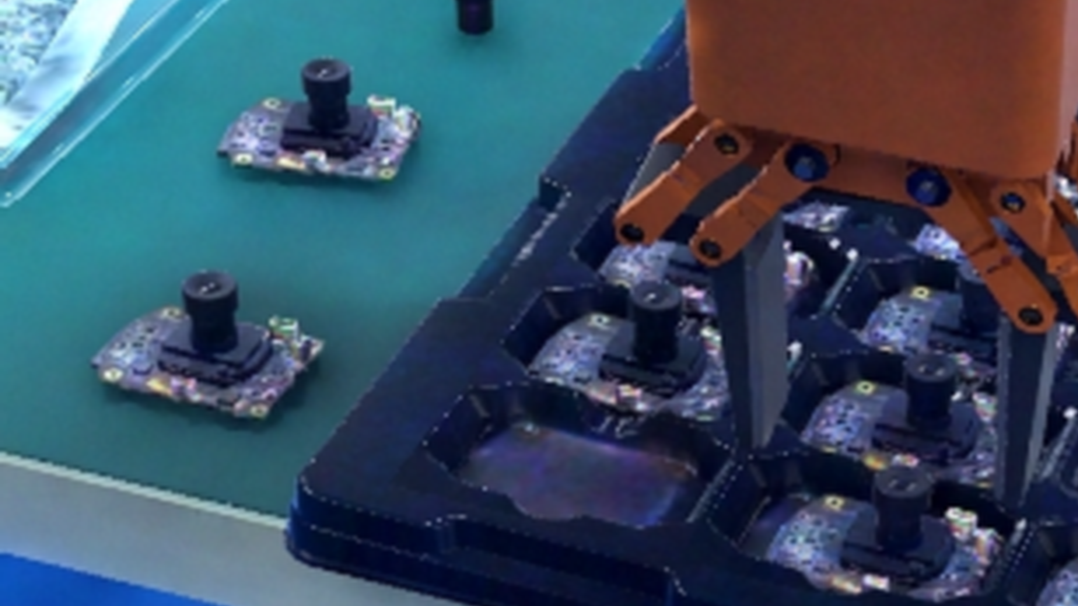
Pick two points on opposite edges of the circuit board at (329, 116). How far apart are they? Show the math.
Real size: about 5.4 cm
Edge pixels: (245, 108), (419, 125)
Size in pixels = sqrt((419 - 245)^2 + (125 - 108)^2) = 175 px
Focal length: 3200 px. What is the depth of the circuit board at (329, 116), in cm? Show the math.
Distance = focal length * real size / size in pixels = 3200 * 5.4 / 175 = 98.7 cm
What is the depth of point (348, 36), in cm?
101.9
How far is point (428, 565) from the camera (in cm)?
79.7
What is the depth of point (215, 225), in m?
0.928
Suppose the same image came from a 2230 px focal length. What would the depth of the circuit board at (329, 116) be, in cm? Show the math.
Distance = focal length * real size / size in pixels = 2230 * 5.4 / 175 = 68.8 cm
